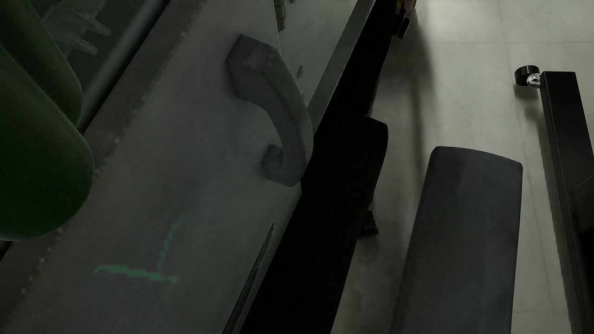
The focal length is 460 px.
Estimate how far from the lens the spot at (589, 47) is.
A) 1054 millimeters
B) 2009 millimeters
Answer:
A) 1054 millimeters
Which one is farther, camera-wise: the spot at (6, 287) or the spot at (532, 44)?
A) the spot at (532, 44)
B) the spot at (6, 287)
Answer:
A) the spot at (532, 44)
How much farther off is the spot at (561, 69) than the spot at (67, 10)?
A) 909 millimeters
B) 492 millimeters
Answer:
A) 909 millimeters
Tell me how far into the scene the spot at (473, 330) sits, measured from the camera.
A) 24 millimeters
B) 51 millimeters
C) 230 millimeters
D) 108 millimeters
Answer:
C) 230 millimeters
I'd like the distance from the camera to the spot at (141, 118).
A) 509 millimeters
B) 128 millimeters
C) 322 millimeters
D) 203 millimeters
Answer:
B) 128 millimeters
